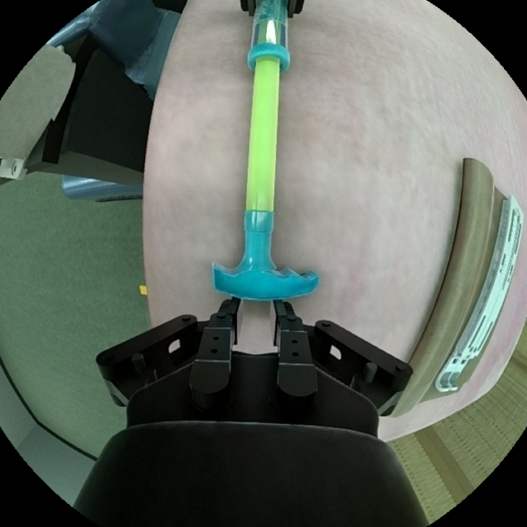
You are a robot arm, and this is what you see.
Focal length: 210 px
[request] Report the horizontal and vertical correction that brings the gripper in line with point (379, 139). [cm]
[reply] right by 10.1, up by 13.6
[request] Distance from the end of the fingers to point (411, 125), please. [cm]
[reply] 21.4
[request] From the jaws, how far left or right is point (433, 255) in cm?
[reply] right by 16.9
[request] Please tell me the depth of point (433, 255) as seen from the camera. [cm]
[reply] 16.0
[request] Approach-axis distance from fingertips to point (379, 139), please. [cm]
[reply] 1.4
